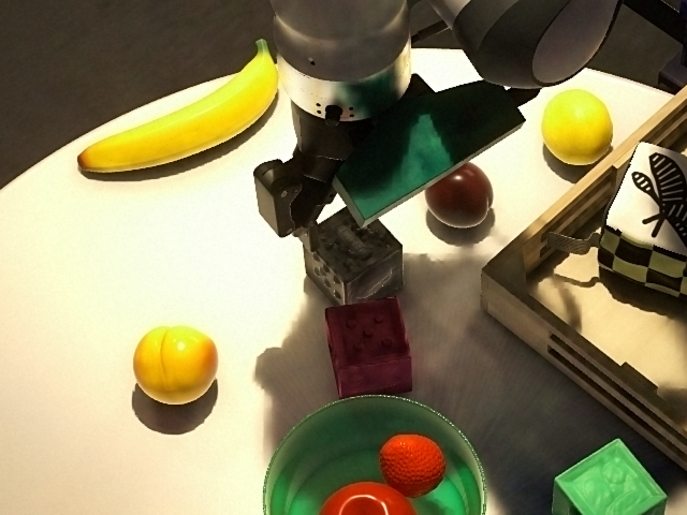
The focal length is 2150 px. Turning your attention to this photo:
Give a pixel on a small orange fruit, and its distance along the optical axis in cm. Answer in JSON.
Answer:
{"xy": [409, 461], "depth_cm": 147.9}

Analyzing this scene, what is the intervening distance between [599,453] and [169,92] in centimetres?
175.3

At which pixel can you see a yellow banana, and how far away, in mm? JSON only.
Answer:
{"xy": [237, 115], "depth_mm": 1704}

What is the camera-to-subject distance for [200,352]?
1557 mm

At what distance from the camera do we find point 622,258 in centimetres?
159.9

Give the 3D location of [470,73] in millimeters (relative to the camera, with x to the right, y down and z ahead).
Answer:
(104, -150, 1755)

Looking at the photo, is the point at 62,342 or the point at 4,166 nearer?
the point at 62,342

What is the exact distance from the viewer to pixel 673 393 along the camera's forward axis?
1582mm

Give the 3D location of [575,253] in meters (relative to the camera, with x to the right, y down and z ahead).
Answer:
(0.175, -0.003, 1.619)

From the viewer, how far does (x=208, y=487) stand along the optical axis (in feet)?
5.114

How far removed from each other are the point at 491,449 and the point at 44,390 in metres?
0.336

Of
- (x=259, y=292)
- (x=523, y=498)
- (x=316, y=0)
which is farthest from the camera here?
(x=259, y=292)

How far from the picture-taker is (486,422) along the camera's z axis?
1579 millimetres

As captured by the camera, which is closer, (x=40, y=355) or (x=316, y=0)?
(x=316, y=0)

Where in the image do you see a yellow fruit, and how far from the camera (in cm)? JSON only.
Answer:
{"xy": [584, 121], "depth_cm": 165.9}

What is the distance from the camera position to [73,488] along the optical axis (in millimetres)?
1563

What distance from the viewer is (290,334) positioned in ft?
5.337

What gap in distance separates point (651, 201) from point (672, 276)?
5.9 cm

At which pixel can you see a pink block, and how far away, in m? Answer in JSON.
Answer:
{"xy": [385, 359], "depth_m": 1.549}

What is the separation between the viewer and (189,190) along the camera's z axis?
5.586ft

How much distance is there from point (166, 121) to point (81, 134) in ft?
4.572
